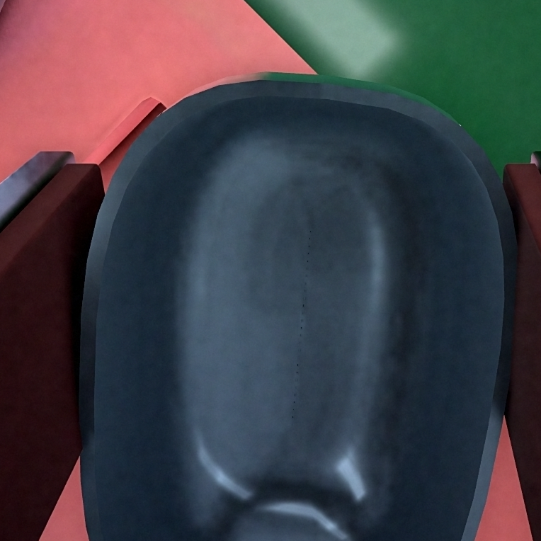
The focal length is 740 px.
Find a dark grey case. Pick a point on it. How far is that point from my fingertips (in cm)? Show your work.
Where the fingertips would meet: pixel (306, 259), depth ≈ 8.0 cm
Dark grey case: pixel (232, 272), depth ≈ 8.5 cm
Ahead = object depth − fingertip depth = 8.5 − 8.0 = 0.5 cm
Right of the fingertips ≈ -0.9 cm
Down from the fingertips ≈ 0.2 cm
Total distance = √(ahead² + right² + down²) = √(0.5² + (-0.9)² + 0.2²) = 1.0 cm
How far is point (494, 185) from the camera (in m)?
0.066
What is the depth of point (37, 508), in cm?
6.1
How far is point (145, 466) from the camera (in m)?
0.085
